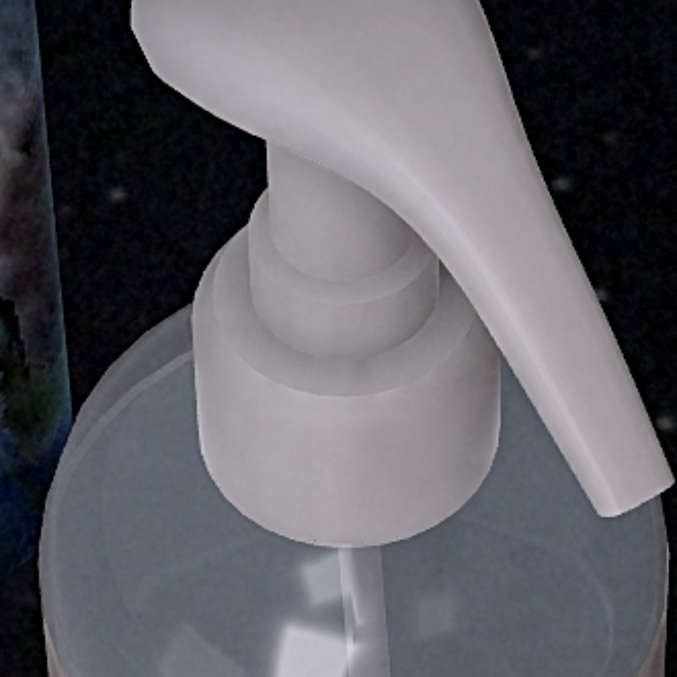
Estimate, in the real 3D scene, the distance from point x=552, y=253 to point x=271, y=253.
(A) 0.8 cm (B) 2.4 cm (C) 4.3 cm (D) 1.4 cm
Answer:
C
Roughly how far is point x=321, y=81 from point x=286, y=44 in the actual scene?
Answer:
0.5 cm
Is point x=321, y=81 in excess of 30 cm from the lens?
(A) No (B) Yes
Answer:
B
